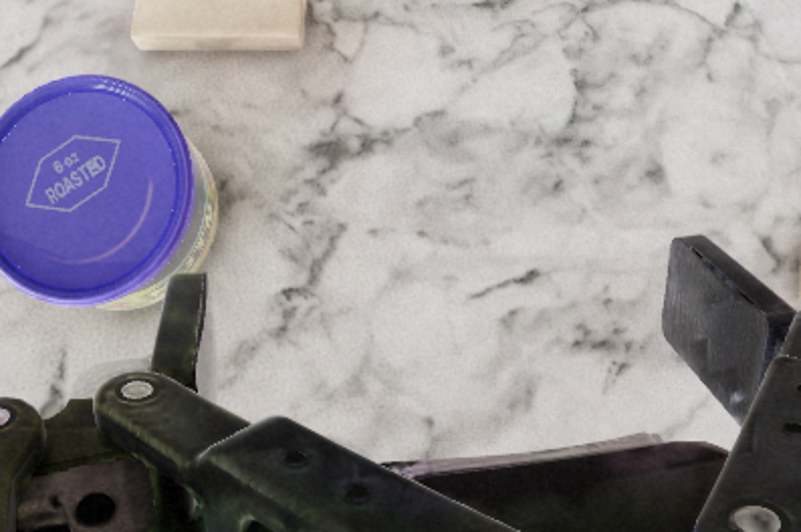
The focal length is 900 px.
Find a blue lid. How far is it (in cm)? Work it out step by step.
Location: (39, 192)
Edges: (82, 74), (82, 306)
Size in pixels = 306 − 74 = 232 px
Actual size ≈ 8.6 cm
Distance from the camera = focal length × actual size ÷ size in pixels = 900 × 8.6 ÷ 232 = 33.4 cm
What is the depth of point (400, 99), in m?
0.385
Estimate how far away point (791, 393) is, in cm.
9.4
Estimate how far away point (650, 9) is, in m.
0.386
